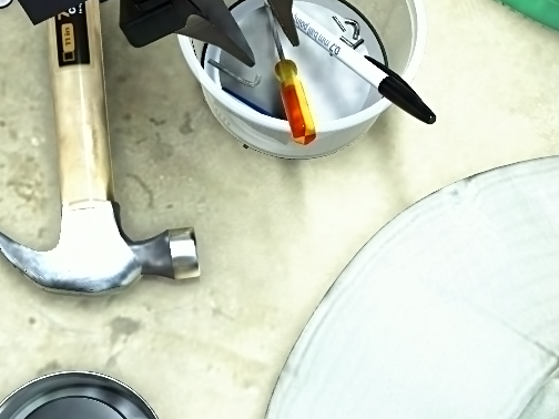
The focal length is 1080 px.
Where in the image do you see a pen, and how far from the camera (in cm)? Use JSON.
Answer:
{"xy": [306, 23], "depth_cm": 53.2}

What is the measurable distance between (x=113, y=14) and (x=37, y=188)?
103 mm

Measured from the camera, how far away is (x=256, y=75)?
1.832 feet

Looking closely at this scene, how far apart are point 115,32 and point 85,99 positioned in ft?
0.174

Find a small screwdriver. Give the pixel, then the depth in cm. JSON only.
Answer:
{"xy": [298, 124], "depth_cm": 47.0}

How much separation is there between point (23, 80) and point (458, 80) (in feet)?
0.745

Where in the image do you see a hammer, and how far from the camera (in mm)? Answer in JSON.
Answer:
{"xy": [81, 261], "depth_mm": 506}

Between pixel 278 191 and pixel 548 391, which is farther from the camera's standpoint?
pixel 278 191

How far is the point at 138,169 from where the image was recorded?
545 millimetres

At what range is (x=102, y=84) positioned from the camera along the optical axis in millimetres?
539

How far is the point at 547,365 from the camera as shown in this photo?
474mm

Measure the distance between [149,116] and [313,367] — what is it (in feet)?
0.526

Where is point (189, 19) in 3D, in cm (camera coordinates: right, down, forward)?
(-3.4, -7.2, 40.8)

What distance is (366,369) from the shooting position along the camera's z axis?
18.80 inches

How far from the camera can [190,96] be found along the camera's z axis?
1.830 feet

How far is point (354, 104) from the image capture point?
56.0cm

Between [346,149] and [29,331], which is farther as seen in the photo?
[346,149]

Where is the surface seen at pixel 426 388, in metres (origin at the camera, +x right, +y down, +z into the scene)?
(0.065, 0.079, 0.471)

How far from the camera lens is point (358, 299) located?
1.587ft

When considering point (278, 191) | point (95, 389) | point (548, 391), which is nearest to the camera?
point (548, 391)
